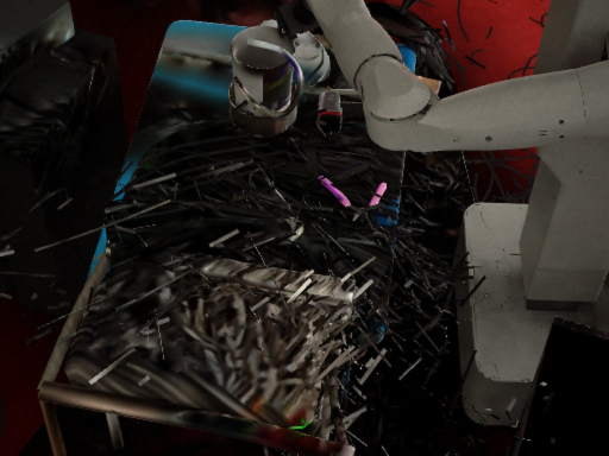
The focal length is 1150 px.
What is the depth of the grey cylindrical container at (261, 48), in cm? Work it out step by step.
Real size ≈ 14.8 cm
Opposite edges: (233, 71), (301, 71)
Size in pixels = 301 - 233 = 68 px
Depth = focal length * real size / size in pixels = 1150 * 14.8 / 68 = 250.3 cm
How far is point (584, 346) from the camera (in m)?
2.200
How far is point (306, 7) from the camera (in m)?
2.262
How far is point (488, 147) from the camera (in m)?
1.844
